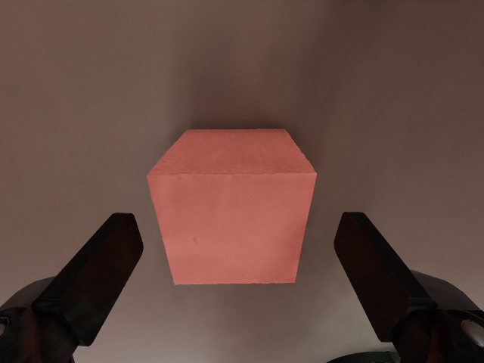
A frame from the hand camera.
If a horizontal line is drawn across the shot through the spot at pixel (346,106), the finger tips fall below it.
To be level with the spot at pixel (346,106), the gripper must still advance 4.3 centimeters.
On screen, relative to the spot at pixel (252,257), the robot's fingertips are higher.
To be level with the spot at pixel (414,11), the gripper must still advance 4.3 centimeters.
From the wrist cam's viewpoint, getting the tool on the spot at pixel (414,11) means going up.
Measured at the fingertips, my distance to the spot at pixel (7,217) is 19.0 centimeters.
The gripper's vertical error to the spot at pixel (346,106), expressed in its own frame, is 4.3 centimeters up.
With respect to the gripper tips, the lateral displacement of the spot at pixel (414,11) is 8.1 centimeters right.
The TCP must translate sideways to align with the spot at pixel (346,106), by 6.1 centimeters right.
